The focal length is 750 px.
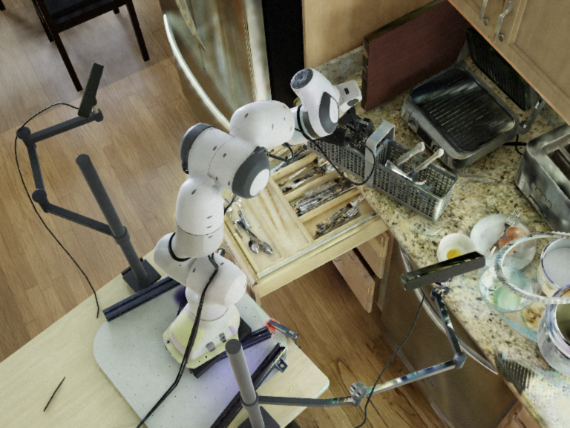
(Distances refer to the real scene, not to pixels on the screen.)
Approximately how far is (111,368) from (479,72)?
1512 mm

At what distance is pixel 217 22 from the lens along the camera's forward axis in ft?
7.765

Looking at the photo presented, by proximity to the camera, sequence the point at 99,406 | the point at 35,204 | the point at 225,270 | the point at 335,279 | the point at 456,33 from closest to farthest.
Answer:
1. the point at 225,270
2. the point at 99,406
3. the point at 456,33
4. the point at 335,279
5. the point at 35,204

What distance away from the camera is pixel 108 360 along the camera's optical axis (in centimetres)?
214.1

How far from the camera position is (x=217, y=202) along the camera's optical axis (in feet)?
5.376

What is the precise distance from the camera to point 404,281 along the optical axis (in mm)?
1760

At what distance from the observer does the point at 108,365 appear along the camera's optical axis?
2133 mm

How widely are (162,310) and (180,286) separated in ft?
0.307

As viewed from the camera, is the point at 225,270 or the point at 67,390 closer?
the point at 225,270

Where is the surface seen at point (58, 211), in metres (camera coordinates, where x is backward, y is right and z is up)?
(-2.073, -0.630, 0.007)

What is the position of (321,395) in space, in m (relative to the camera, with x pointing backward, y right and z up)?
(-2.901, 0.143, -0.706)

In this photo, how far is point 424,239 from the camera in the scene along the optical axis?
7.191 feet

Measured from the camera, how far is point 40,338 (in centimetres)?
218.9

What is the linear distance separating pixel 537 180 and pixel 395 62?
1.844 ft

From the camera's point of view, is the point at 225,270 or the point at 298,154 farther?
the point at 298,154

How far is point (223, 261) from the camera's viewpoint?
5.942ft

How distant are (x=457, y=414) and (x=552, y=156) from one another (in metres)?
0.986
